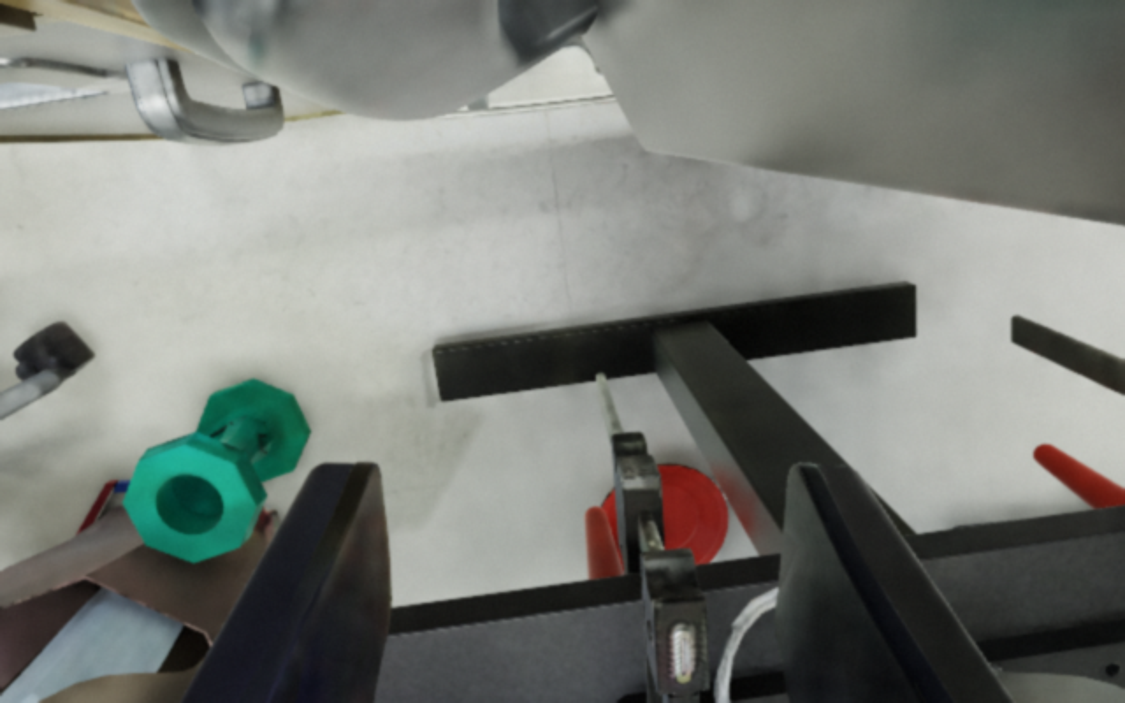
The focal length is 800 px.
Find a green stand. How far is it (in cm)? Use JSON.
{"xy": [176, 489], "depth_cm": 85.1}
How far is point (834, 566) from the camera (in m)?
0.068
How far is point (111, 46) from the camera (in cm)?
29.0
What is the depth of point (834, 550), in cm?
6.8
